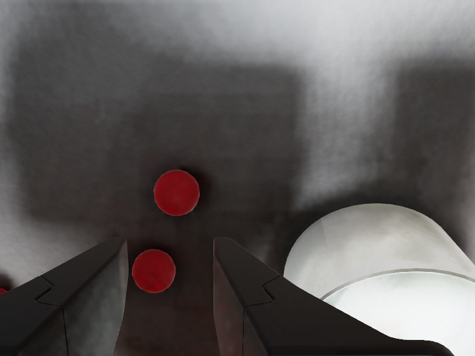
Robot self-check: advance 5 centimeters in gripper direction; still short of the berry near x=149, y=266? Yes or no?

no

What forward advance puts the fingertips level with pixel x=355, y=145 (cm)? Digits only.

3.9

Along the tool's pointing axis, how far past the tip is pixel x=185, y=112 (cm)? Digits only.

3.9

Determine the left-right offset of the berry near x=149, y=266 from the fingertips. Give it in cm.

left 0.8

Compute the up-down displacement of pixel x=355, y=145 from the gripper's pointing axis in the tool frame. Give it in cm.

up 1.0

What lateral correction lines the TCP up with pixel x=185, y=112 (cm)?

right 0.3

Right or left: which way to slide the gripper toward pixel x=355, y=145?

right

